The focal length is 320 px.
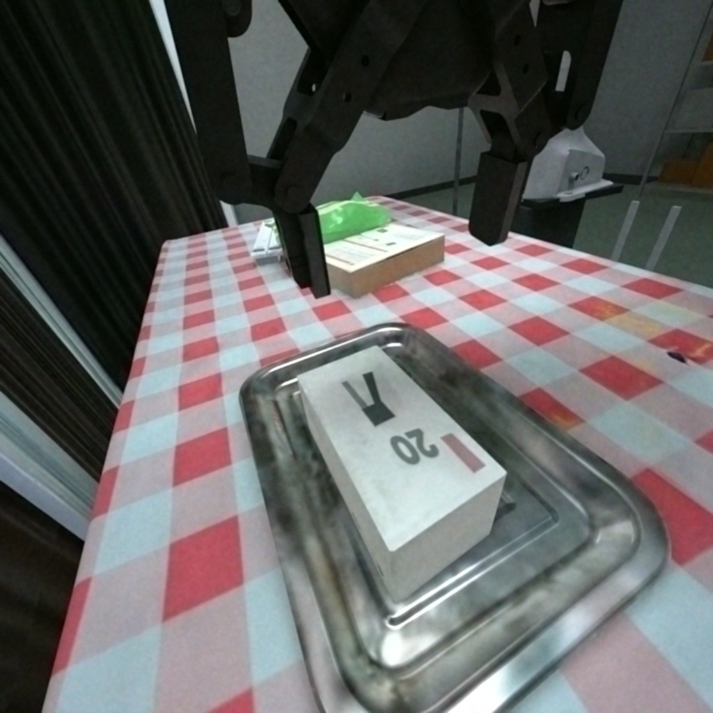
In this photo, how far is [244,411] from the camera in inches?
9.71

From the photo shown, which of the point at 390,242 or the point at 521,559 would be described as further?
the point at 390,242

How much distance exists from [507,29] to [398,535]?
6.64 inches

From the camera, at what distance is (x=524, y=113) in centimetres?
11.7

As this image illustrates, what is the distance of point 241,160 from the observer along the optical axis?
0.09 m

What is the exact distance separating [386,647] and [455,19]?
22.8cm

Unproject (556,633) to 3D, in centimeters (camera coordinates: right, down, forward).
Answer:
(7.8, 10.7, 12.3)

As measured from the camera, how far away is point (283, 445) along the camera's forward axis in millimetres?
226

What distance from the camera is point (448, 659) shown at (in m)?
0.13

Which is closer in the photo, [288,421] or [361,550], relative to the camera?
[361,550]

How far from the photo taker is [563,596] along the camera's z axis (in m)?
0.14

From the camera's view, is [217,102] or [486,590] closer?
[217,102]

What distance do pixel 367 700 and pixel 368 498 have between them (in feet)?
0.22

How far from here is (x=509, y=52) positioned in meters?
0.10

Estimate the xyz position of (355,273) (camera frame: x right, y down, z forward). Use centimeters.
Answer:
(-0.1, -10.3, 39.3)

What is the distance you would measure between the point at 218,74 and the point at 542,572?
22.5 centimetres

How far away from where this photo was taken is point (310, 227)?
114mm
